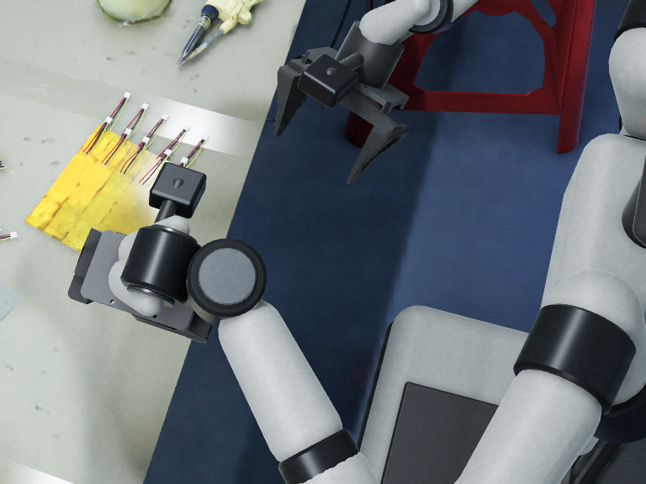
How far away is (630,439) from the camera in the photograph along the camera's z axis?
1.33m

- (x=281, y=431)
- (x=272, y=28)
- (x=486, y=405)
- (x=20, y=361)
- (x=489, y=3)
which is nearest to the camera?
(x=281, y=431)

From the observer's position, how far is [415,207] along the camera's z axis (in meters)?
2.46

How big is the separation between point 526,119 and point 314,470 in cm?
149.8

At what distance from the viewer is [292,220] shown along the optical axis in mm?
2429

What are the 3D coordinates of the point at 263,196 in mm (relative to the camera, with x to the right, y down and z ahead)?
(-98, -76, 2447)

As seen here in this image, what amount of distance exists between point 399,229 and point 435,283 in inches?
4.38

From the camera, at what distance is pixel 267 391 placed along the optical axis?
1163 millimetres

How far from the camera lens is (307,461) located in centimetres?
115.1

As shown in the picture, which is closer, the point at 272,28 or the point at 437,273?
the point at 272,28

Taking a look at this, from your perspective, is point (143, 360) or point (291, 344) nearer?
point (291, 344)

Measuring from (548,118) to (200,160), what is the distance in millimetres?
1092

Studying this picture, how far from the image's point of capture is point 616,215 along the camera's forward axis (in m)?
1.38

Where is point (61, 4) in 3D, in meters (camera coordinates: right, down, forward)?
(-0.298, -0.271, 1.686)

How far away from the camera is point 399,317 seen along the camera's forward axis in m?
2.16

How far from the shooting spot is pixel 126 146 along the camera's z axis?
1.60 meters

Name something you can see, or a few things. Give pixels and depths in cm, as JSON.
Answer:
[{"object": "yellow soldering gun", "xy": [216, 7], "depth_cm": 167.5}, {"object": "yellow rectangular panel", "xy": [92, 183], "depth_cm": 157.9}]

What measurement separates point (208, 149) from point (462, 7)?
34.3cm
